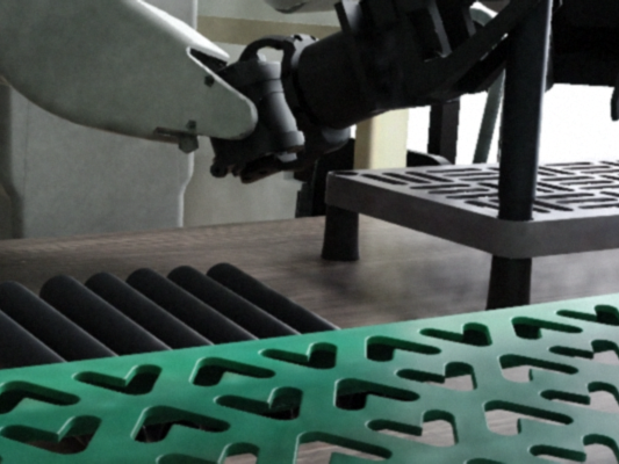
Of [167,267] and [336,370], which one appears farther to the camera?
[167,267]

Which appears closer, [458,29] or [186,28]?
[458,29]

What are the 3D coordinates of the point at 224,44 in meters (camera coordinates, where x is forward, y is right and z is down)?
(2.472, -0.177, -0.392)

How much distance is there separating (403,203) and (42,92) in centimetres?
24.4

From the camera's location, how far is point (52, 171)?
103.4 cm

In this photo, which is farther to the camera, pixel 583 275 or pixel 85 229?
pixel 85 229

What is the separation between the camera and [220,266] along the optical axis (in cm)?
69.6

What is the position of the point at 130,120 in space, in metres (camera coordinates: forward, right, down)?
(0.749, -0.114, -0.071)

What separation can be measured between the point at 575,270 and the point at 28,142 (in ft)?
1.571

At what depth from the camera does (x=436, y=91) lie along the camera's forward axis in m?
0.667

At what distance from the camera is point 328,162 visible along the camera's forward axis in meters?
2.017

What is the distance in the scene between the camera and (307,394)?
0.353 m

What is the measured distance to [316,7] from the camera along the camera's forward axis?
3.933ft

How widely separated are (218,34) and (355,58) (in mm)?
1264

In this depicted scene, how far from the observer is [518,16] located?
646 millimetres

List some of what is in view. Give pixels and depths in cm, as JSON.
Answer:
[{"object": "gray perforated shelf panel", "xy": [423, 203], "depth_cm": 73.4}, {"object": "long black tube", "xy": [518, 94], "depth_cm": 65.8}, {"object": "short dark foot tube", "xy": [335, 237], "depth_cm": 82.3}]

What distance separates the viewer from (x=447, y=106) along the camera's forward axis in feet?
6.187

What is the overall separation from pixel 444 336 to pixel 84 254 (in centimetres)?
44.5
